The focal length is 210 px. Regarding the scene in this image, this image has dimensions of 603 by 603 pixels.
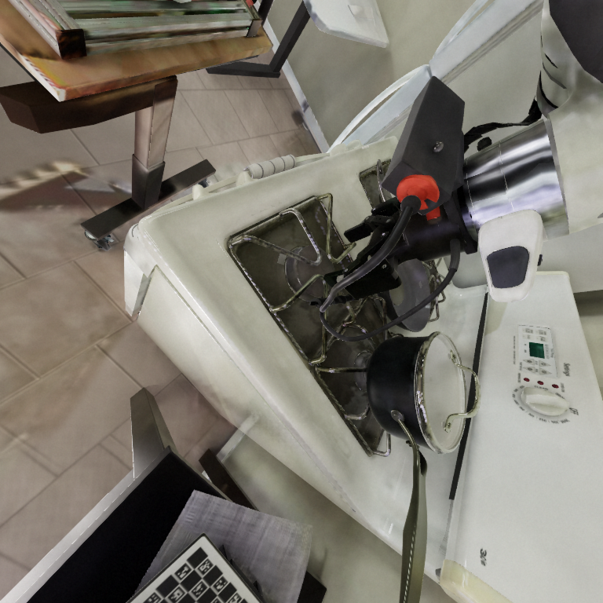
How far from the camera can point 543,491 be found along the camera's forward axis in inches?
11.34

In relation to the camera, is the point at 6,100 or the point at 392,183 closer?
the point at 392,183

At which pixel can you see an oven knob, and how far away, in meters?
[539, 397], 0.358 meters

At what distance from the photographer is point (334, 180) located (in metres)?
0.43

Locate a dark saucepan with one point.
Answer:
(392,371)

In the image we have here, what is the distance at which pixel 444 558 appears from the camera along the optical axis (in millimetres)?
294

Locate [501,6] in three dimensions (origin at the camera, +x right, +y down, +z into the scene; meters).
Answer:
(0.417, -0.616, 0.448)

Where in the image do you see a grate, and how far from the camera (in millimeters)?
(352, 246), 384 millimeters

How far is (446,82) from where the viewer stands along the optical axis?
21.71 inches

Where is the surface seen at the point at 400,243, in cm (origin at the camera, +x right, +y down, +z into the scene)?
(10.4, -6.2, 22.7)

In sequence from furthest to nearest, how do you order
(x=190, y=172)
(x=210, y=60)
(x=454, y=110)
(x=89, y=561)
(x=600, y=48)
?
(x=190, y=172), (x=210, y=60), (x=89, y=561), (x=454, y=110), (x=600, y=48)

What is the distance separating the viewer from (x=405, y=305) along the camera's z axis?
544 mm

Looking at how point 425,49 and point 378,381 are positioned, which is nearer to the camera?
point 378,381

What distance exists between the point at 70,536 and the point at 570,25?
2.431ft

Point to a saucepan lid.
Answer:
[435, 414]

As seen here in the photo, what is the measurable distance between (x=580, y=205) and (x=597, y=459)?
0.40 metres

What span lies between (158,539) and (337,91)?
2.37 m

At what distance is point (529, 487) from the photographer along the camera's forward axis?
0.29 metres

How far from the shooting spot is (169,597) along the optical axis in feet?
0.92

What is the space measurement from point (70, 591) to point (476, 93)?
3.783 feet

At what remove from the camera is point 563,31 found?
123 mm
